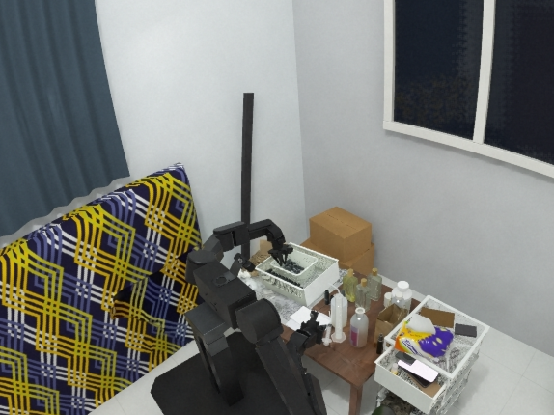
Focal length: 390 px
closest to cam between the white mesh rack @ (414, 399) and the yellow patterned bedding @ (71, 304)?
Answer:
white mesh rack
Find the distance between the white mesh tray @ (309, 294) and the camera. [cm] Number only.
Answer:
179
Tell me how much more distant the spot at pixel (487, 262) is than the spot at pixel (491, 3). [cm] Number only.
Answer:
55
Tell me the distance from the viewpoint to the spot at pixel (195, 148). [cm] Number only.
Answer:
207
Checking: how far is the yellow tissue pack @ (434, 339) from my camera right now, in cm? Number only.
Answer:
124
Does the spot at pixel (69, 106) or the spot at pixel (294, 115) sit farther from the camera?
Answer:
spot at pixel (294, 115)
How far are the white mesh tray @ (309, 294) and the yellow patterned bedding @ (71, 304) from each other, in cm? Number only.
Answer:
114
